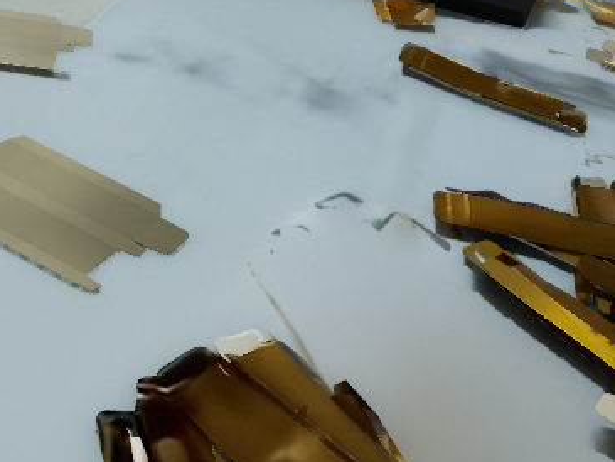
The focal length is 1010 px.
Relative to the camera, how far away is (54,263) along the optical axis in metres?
0.47

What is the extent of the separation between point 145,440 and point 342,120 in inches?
12.26

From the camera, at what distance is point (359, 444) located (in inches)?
15.15

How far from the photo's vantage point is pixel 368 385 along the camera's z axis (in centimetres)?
45.6

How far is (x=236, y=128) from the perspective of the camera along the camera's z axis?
611 millimetres

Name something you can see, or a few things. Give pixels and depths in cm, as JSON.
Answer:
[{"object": "beige cardboard blank", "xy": [41, 49], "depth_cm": 63.6}]

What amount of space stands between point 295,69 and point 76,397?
34.2 cm

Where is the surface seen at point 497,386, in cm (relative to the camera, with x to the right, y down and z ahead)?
(8.8, 7.2, 47.4)

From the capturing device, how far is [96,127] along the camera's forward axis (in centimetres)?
57.9

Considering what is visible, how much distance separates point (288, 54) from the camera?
0.71 m

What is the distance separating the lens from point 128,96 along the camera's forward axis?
61.5 centimetres

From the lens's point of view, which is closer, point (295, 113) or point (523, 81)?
point (295, 113)

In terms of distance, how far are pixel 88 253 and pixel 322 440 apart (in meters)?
0.17

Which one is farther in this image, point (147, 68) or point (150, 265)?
point (147, 68)

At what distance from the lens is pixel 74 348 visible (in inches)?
17.07

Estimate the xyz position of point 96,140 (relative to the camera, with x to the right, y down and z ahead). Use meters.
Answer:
(-0.119, -0.051, 0.568)

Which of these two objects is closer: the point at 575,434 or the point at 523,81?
the point at 575,434

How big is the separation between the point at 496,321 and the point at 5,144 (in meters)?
0.28
